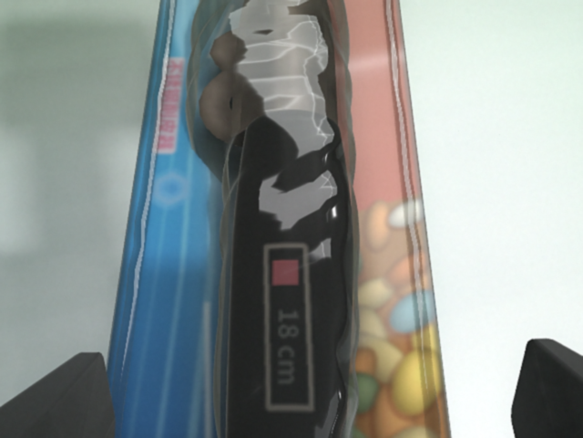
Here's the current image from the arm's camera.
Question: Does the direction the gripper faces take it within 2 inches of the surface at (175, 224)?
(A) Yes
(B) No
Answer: (A)

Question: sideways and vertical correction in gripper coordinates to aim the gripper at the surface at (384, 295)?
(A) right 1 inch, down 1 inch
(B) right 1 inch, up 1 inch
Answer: (A)

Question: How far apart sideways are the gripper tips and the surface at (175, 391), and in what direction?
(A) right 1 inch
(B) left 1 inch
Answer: (B)

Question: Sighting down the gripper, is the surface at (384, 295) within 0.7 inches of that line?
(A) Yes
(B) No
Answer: (B)

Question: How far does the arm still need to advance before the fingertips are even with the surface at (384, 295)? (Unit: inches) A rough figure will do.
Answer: 2 inches.

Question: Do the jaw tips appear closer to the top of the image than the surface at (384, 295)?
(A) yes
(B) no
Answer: (B)

